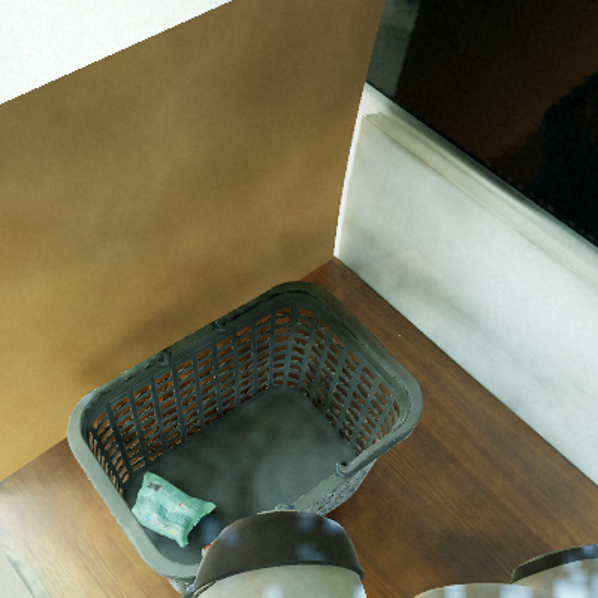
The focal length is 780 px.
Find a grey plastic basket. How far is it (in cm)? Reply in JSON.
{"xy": [241, 446], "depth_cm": 128.9}
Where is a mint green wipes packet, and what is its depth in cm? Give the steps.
Location: (157, 497)
Opposite edges: (137, 495), (195, 524)
Size in pixels = sqrt((195 - 137)**2 + (524 - 495)**2) = 65 px
Real size ~ 10.4 cm
Distance = focal length * real size / size in pixels = 780 * 10.4 / 65 = 124.8 cm
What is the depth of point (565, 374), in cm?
122.1
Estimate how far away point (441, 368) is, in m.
1.426
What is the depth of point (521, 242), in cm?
115.2
